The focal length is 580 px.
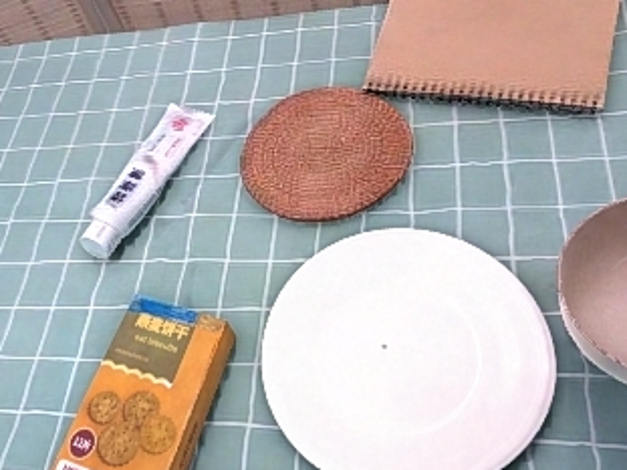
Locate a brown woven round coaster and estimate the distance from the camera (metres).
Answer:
(291,146), 0.551 metres

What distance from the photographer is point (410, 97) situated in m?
0.570

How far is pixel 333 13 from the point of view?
0.653 meters

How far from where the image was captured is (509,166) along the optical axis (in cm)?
51.1

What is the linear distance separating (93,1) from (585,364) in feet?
3.095

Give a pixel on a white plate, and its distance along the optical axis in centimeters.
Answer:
(416,372), 41.8 centimeters

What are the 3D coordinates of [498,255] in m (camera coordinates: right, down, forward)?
(0.143, 0.018, 0.465)

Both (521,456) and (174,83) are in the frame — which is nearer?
(521,456)

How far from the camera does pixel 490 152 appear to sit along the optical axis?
1.713 feet

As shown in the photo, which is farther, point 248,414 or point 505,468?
point 248,414

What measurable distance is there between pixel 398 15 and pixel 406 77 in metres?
0.086

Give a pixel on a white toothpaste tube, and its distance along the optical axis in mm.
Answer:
[172, 140], 573 mm

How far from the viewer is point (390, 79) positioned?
1.888ft

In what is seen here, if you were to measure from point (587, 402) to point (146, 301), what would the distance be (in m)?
0.330

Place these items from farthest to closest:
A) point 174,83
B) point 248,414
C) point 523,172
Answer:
point 174,83, point 523,172, point 248,414

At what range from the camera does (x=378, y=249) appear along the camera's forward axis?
1.544 feet

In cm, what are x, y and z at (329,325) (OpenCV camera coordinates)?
(1.1, 7.2, 44.8)

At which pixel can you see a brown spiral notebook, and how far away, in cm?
(480, 21), 59.4 cm

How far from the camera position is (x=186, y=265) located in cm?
50.3

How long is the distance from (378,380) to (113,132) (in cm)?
38.5

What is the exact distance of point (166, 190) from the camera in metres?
0.554
